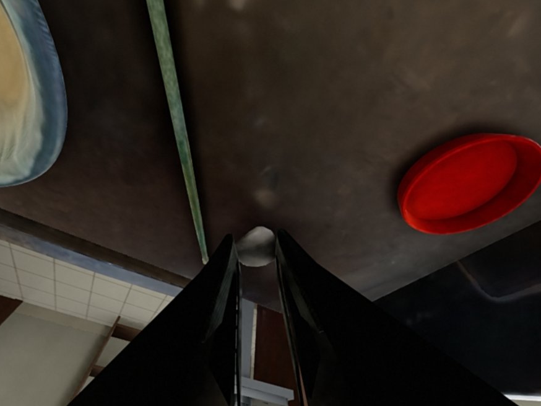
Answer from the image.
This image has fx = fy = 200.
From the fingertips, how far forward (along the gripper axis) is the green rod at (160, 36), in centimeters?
1.6 centimeters

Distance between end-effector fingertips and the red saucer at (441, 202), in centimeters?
9.7 centimeters

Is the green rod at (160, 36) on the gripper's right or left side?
left

